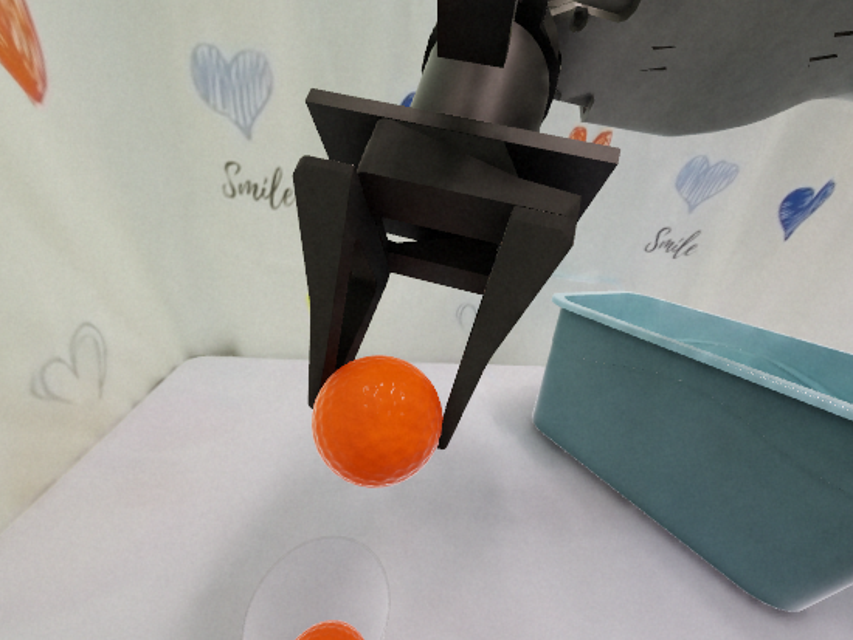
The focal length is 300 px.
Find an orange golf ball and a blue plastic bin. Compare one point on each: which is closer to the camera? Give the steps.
Orange golf ball: pixel (374, 419), depth ≈ 8.1 cm
Blue plastic bin: pixel (703, 408), depth ≈ 25.7 cm
Compare the depths: 8.1 < 25.7
Closer to the camera: orange golf ball
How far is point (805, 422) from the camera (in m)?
0.210
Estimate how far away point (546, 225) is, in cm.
8.6
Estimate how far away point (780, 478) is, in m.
0.225
